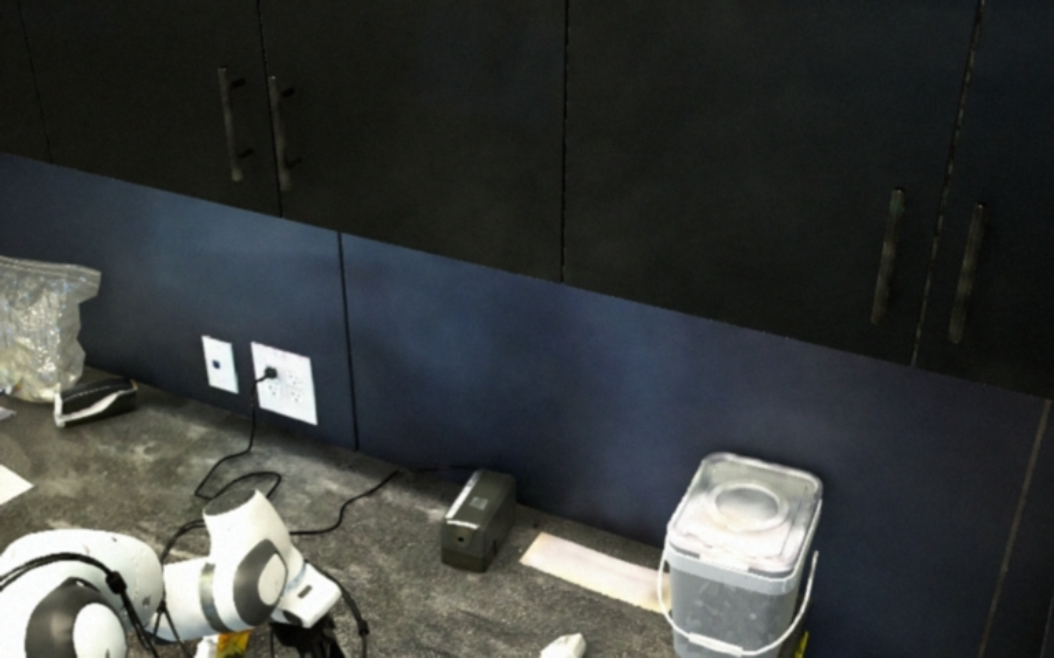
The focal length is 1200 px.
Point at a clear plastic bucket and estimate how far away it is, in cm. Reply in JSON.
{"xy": [732, 596], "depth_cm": 171.2}
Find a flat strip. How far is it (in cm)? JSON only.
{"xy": [634, 592], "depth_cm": 196.2}
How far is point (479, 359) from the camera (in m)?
2.049
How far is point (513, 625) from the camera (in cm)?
190.1
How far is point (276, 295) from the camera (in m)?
2.203
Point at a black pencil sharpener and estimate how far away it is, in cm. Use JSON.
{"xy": [486, 501], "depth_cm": 201.3}
